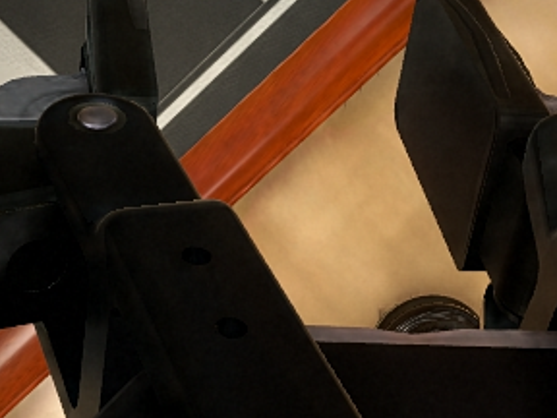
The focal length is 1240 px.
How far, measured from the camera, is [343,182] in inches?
11.30

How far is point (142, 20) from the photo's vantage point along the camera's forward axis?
147 mm

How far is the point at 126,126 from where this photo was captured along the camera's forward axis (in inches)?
4.81

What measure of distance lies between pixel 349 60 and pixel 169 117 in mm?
38

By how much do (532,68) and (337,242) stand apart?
0.06 m

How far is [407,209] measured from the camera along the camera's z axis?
11.50 inches

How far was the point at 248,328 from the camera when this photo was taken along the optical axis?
9.1 cm

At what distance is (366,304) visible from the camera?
299mm

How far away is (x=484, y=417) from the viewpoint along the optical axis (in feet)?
0.33

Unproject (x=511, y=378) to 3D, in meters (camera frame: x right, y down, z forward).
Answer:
(0.018, 0.013, 0.104)

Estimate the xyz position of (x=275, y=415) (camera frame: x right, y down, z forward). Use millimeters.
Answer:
(0, 14, 85)

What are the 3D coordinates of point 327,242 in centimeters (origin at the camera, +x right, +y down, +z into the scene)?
(1.1, 0.8, 29.1)

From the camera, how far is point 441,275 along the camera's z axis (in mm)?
299

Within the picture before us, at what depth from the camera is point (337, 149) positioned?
28.4 centimetres
